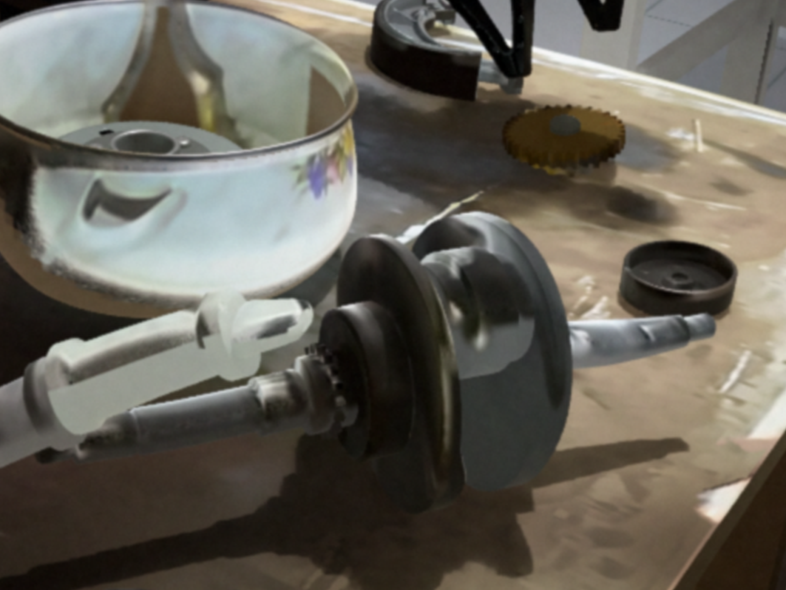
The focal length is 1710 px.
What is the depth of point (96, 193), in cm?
69.2
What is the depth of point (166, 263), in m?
0.704
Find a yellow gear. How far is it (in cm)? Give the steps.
Location: (569, 139)
Opposite edges: (502, 130), (623, 148)
Span in pixels = √((623 - 502)² + (148 - 130)²) = 122 px
True span ≈ 6.5 cm
Distance = focal length × true span / span in pixels = 1710 × 6.5 / 122 = 91.1 cm
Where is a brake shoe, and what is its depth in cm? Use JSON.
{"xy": [447, 73], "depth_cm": 96.5}
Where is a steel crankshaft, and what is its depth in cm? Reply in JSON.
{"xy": [394, 389], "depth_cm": 59.1}
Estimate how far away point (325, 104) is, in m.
0.818
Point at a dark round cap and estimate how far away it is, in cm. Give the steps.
Location: (681, 291)
Opposite edges: (620, 275), (736, 281)
Span in pixels = √((736 - 620)² + (281 - 275)²) = 116 px
True span ≈ 5.2 cm
Distance = focal length × true span / span in pixels = 1710 × 5.2 / 116 = 76.7 cm
